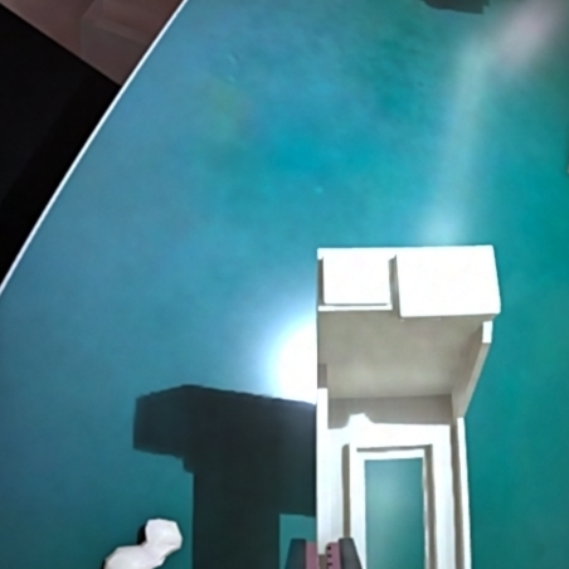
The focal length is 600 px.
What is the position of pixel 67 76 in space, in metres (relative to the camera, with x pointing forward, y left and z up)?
(0.767, 0.308, 0.280)

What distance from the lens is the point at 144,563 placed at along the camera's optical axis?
0.195m

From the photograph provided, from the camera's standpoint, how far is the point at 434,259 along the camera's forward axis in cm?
14.9

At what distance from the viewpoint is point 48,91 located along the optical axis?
2.466ft

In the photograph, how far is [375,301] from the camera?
147 mm

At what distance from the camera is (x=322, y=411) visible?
0.547 ft

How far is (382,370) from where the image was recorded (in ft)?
0.575

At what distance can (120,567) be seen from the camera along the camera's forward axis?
0.629 feet

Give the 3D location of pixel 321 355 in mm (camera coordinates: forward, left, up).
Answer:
(168, -10, -20)

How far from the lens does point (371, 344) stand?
0.162 meters

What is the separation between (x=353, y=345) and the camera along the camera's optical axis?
163mm

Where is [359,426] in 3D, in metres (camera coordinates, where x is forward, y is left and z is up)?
(0.187, -0.023, -0.045)
